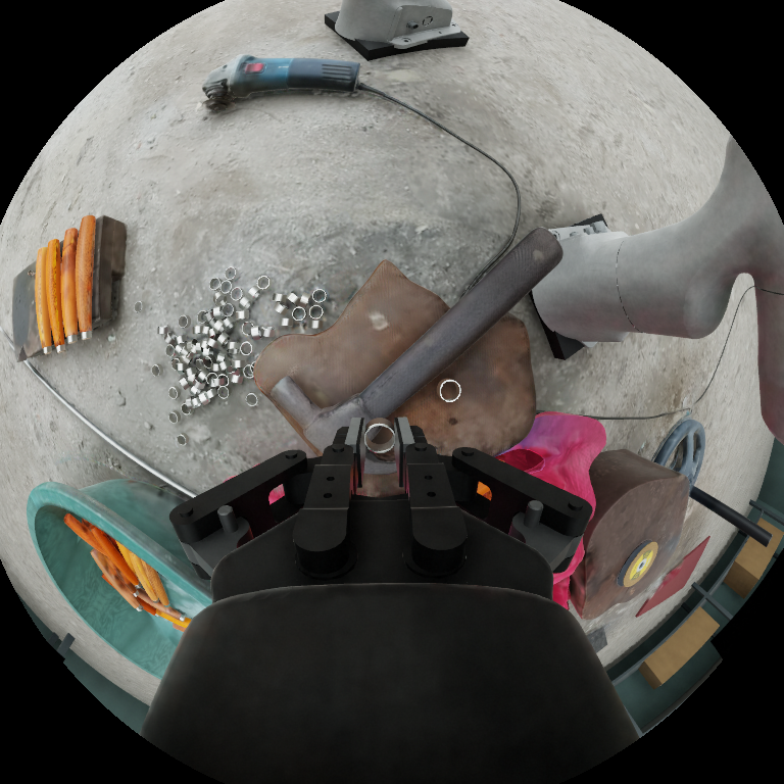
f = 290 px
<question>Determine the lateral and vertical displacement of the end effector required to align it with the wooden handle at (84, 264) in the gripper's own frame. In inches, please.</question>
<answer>Left 15.6 inches and up 6.8 inches</answer>
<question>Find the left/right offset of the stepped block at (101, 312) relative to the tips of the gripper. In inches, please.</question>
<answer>Left 15.1 inches</answer>
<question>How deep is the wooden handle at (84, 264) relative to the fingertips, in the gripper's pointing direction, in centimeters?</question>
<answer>11.6 centimeters</answer>
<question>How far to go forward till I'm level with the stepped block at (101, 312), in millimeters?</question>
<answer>142 millimeters</answer>
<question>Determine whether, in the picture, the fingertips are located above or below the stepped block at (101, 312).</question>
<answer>Below</answer>
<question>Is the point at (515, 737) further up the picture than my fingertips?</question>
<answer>No</answer>
